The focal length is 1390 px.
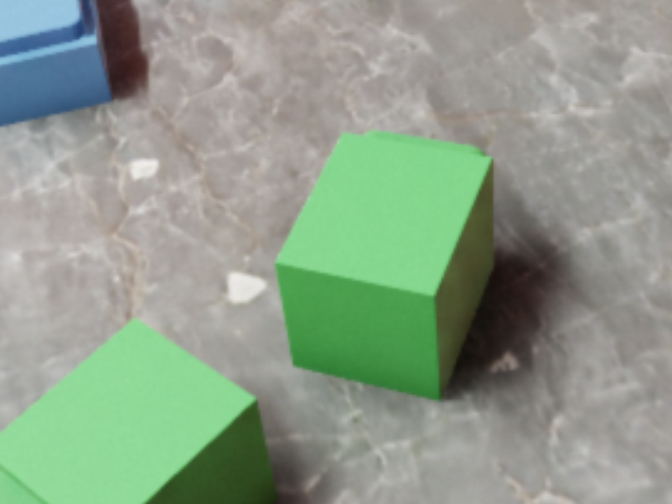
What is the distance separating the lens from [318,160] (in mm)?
330

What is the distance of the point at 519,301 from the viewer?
295 millimetres

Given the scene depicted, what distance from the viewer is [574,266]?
0.985 feet

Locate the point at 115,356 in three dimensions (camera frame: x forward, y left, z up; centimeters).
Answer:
(25.2, 4.0, -1.9)

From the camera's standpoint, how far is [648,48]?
0.347m

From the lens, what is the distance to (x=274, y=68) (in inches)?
14.01

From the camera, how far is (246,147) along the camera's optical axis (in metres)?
0.336

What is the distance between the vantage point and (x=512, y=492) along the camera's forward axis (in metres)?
0.263

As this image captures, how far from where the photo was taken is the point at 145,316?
30.1 centimetres

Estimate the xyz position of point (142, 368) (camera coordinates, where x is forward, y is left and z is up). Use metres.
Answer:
(0.250, 0.035, -0.021)

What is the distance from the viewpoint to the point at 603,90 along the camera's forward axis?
338mm
